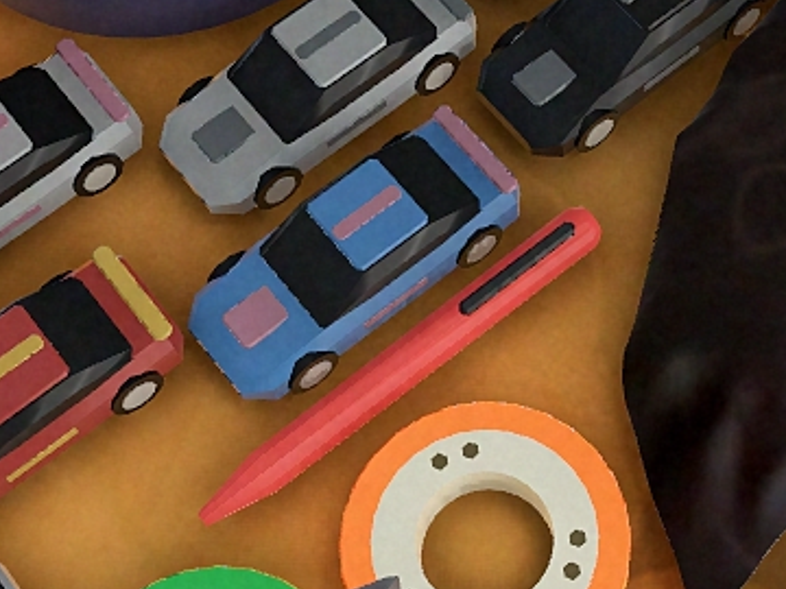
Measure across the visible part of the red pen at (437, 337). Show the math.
Actual size ~ 9.4 cm
Opposite edges: (201, 519), (593, 218)
Size in the image = sqrt((593 - 201)**2 + (519 - 218)**2) = 494 px
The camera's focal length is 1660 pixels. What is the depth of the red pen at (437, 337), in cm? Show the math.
Depth = focal length * actual size / size in the image = 1660 * 9.4 / 494 = 31.6 cm
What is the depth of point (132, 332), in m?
0.32
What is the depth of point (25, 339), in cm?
30.8
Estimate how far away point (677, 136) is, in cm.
33.8
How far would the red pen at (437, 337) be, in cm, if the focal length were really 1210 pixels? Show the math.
Depth = focal length * actual size / size in the image = 1210 * 9.4 / 494 = 23.0 cm
